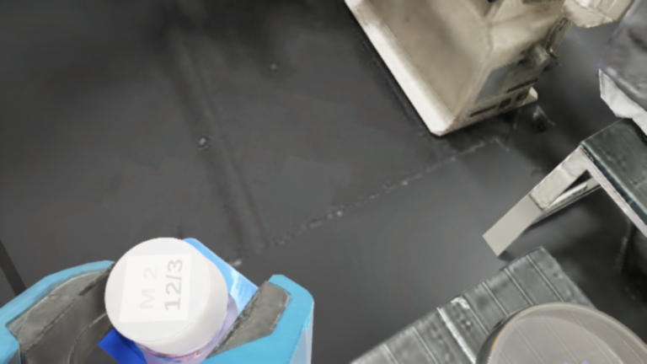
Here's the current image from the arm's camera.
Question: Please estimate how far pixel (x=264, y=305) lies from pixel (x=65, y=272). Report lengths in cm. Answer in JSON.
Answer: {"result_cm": 8.4}

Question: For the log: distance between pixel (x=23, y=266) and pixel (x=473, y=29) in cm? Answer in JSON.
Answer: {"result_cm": 41.6}

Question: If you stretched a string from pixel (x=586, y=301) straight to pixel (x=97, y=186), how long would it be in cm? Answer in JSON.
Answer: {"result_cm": 37.1}

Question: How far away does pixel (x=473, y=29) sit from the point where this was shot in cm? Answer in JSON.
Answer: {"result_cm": 42.0}

